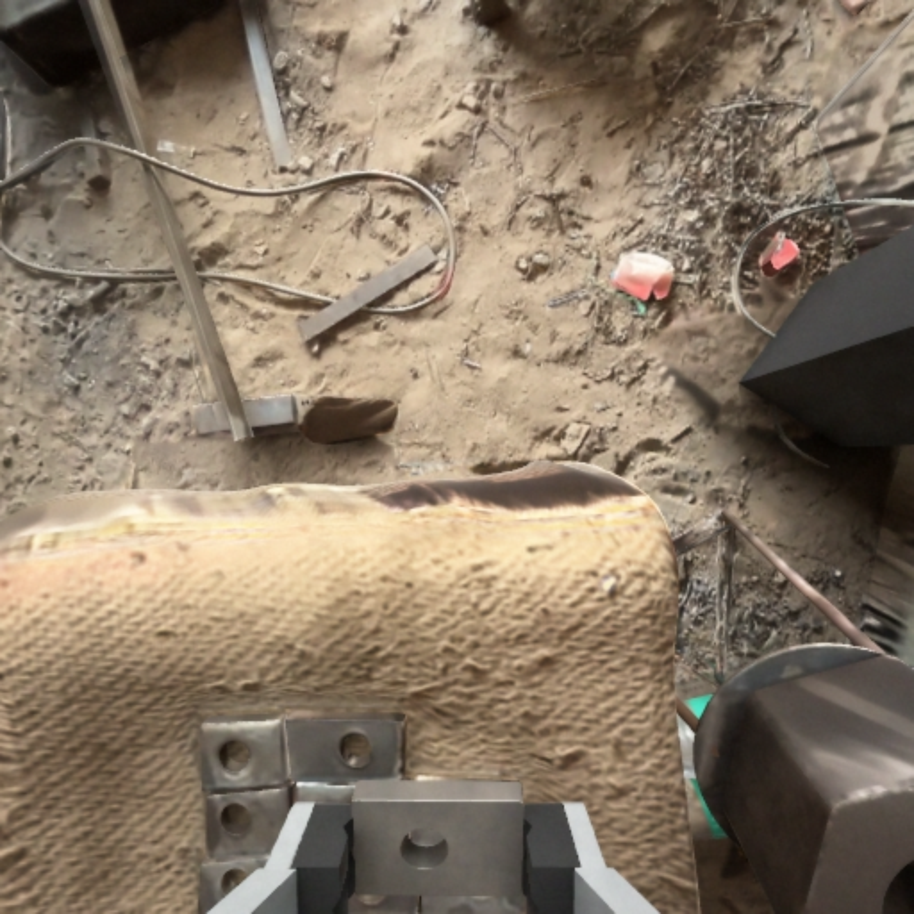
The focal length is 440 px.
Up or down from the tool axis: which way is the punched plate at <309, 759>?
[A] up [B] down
[B] down
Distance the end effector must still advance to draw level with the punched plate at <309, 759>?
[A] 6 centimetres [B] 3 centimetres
[A] 6 centimetres
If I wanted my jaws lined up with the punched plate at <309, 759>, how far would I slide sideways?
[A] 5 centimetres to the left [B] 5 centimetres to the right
[A] 5 centimetres to the left
